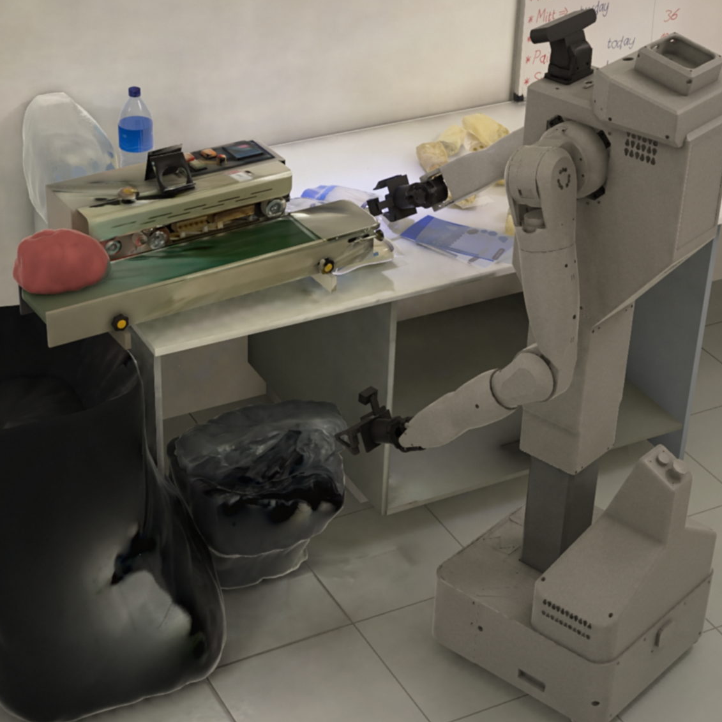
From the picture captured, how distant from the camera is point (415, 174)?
4564 mm

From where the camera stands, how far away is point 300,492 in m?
4.09

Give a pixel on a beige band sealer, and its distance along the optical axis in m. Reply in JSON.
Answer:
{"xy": [244, 183], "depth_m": 3.886}

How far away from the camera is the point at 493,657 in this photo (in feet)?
13.09

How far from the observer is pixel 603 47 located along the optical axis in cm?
505.2

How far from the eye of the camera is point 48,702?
12.439ft

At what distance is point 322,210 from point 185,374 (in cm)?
107.8

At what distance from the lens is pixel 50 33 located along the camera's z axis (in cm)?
422.0

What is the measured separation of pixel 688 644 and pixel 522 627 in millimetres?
482

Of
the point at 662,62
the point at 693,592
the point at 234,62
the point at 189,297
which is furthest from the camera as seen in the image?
the point at 234,62

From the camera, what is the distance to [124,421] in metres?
3.63

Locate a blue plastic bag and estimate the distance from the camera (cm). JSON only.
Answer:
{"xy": [458, 234], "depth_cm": 425.2}

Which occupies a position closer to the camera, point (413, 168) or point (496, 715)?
point (496, 715)

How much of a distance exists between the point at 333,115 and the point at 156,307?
1.22 m

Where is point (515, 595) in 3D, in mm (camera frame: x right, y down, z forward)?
(359, 547, 3967)

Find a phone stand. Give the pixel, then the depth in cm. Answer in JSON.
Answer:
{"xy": [166, 158], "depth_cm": 382.8}

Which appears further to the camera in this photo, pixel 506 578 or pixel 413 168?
pixel 413 168

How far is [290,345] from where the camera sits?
15.397 ft

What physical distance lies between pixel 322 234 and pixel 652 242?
2.759 feet

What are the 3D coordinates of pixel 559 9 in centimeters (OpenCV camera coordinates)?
(57.4, -101.5, 491.1)
